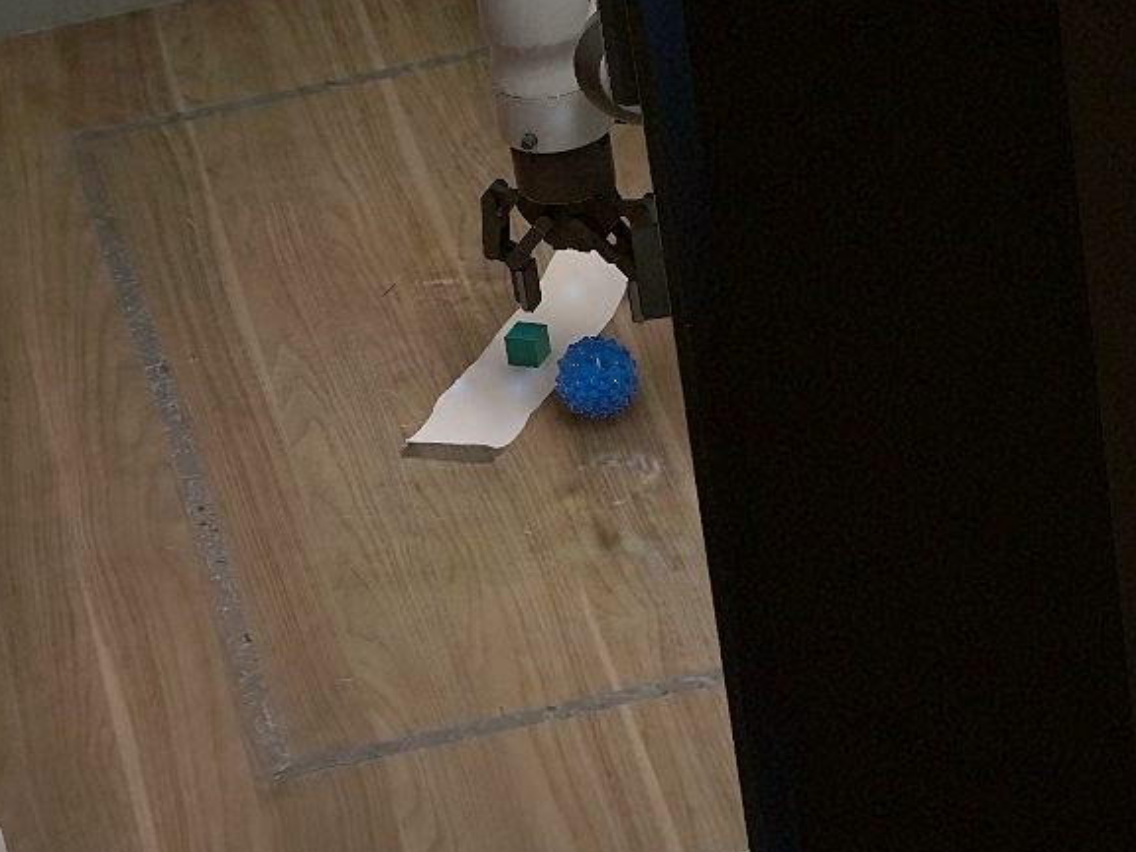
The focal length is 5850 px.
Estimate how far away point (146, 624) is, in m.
4.29
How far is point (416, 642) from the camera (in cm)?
422.1
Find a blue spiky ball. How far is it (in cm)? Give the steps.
Pixel: (595, 392)
Edge pixels: (596, 336), (596, 418)
Size in the image = 418 - 336 = 82 px
Physical size ≈ 6.3 cm
Depth = focal length * physical size / size in the image = 5850 * 6.3 / 82 = 449.5 cm
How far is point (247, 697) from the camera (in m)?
4.19
